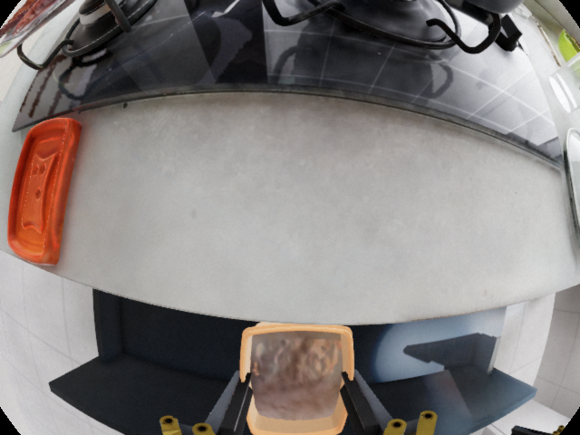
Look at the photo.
(1) Let me know the depth of the stove burner grate at (117, 12). Measure in inches. Answer in a sentence.
Solution: From the lens, the stove burner grate at (117, 12) is about 3 in away.
(2) What's the range from the camera to the point at (488, 54)? Measure in inches. Answer in a sentence.
Solution: The estimated depth of the point at (488, 54) from the camera is 5 in.
(3) distance from the point at (381, 390) to the point at (158, 36)? Measure in inches. Answer in a sentence.
Solution: The distance separating the point at (381, 390) and the point at (158, 36) is roughly 20 in.
(4) Seen from the camera, which is farther off, the point at (158, 36) or the point at (188, 315)? Answer in a sentence.
Solution: Between the point at (158, 36) and the point at (188, 315), the object deeper in the scene is the point at (188, 315).
(5) What distance separates the orange plastic lid at (41, 192) from the camera? Measure in inches. Answer in a sentence.
Solution: The camera's distance to the orange plastic lid at (41, 192) comes out to 4 in.
